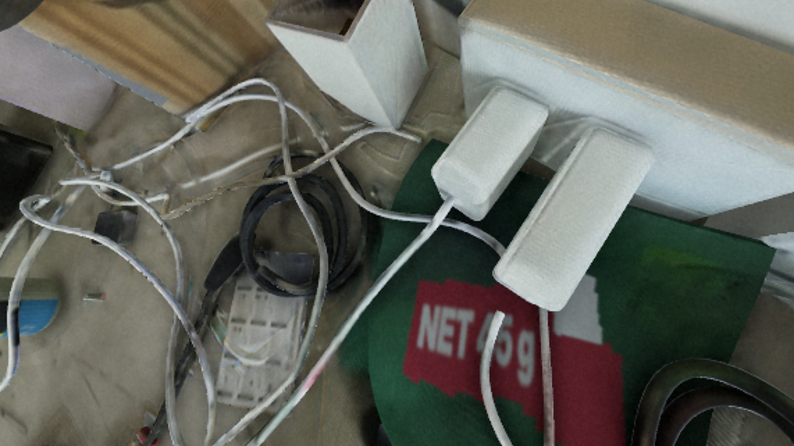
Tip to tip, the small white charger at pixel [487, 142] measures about 4.9 cm.
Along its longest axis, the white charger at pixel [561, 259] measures 6.6 cm.
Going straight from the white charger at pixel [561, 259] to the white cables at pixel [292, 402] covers 11.6 cm.
